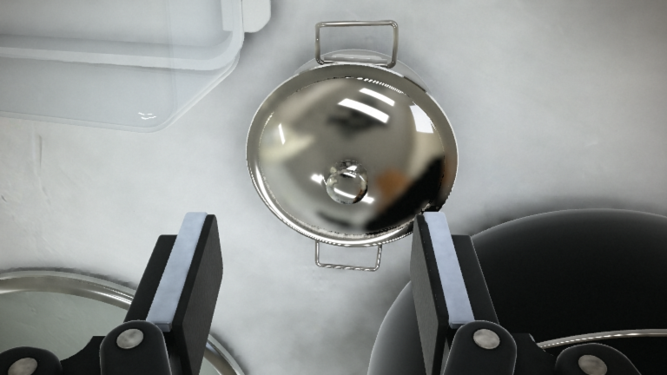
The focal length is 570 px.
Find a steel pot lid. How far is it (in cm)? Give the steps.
Pixel: (343, 179)
Opposite edges: (245, 154), (458, 154)
Apparent size = 458 - 245 = 213 px
Physical size ≈ 9.6 cm
Depth = focal length · physical size / apparent size = 570 · 9.6 / 213 = 25.7 cm
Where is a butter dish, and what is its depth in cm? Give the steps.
Pixel: (258, 14)
Opposite edges: (239, 25), (265, 25)
Apparent size = 265 - 239 = 26 px
Physical size ≈ 1.2 cm
Depth = focal length · physical size / apparent size = 570 · 1.2 / 26 = 26.3 cm
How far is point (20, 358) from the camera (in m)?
0.107
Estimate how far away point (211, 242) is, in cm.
14.6
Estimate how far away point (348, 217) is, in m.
0.266
